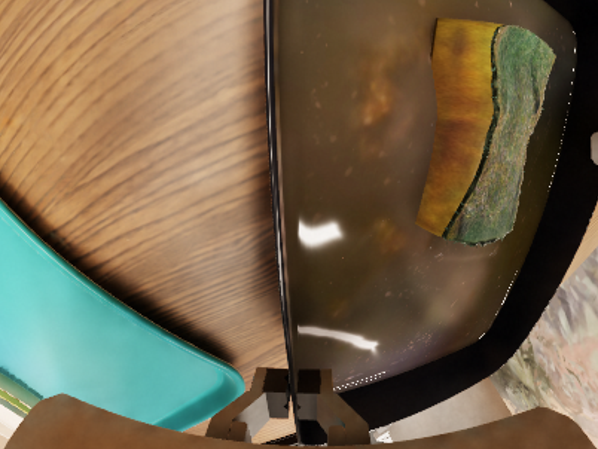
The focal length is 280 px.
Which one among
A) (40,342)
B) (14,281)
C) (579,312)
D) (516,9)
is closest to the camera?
(516,9)

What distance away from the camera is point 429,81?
85 mm

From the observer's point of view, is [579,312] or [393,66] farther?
[579,312]

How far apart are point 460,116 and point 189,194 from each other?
0.125 m

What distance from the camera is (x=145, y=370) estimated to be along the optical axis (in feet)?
0.587

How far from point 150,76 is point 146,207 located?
2.54 inches

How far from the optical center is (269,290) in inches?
6.85

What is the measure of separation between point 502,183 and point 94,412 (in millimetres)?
174

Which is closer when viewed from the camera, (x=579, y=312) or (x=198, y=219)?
(x=198, y=219)

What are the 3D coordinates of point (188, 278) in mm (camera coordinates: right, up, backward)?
(-66, -31, -155)

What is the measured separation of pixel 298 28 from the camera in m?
0.070

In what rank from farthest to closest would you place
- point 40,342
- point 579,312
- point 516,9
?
point 579,312
point 40,342
point 516,9

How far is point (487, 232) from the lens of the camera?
0.327 feet

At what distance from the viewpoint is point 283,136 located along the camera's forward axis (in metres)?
0.084

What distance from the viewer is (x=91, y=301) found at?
0.461 ft

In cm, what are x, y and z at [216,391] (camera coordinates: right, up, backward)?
(-7.4, -14.3, -20.6)

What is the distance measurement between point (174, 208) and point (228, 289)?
60 millimetres

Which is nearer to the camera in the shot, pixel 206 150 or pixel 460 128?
pixel 460 128

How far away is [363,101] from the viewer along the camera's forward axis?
85mm

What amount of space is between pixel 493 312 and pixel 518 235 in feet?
0.254

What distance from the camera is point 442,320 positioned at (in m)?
0.161

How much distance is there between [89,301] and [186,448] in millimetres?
131

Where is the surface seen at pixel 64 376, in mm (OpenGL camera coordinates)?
(-215, -131, -163)
